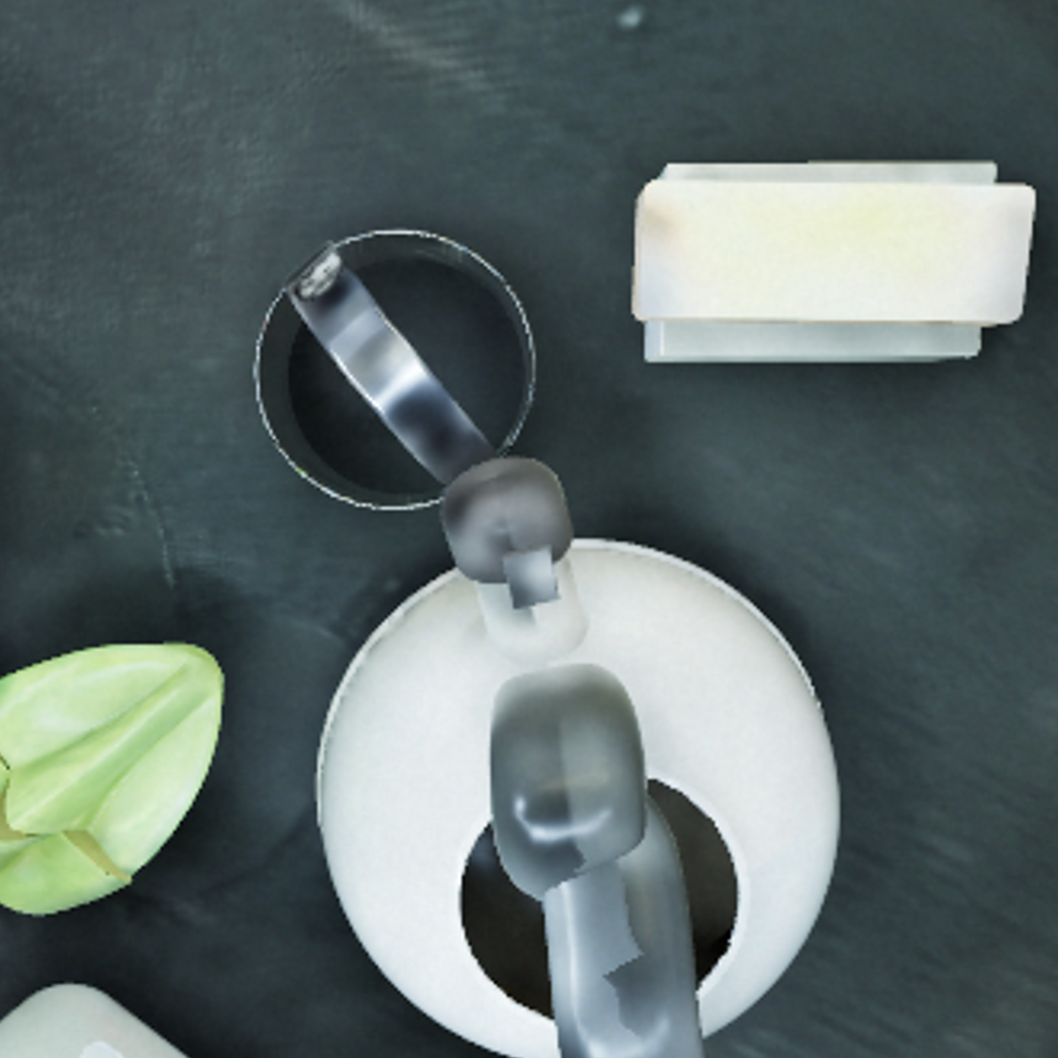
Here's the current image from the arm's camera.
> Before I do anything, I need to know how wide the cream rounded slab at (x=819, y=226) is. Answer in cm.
2.6cm
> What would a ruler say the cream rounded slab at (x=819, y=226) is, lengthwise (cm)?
My estimate is 7.8cm.
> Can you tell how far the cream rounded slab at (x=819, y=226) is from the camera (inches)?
Close to 8.2in.
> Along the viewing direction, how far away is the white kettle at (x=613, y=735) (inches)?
Maybe 5.7in.
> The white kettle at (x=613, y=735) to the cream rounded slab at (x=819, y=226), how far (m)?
About 0.123m.
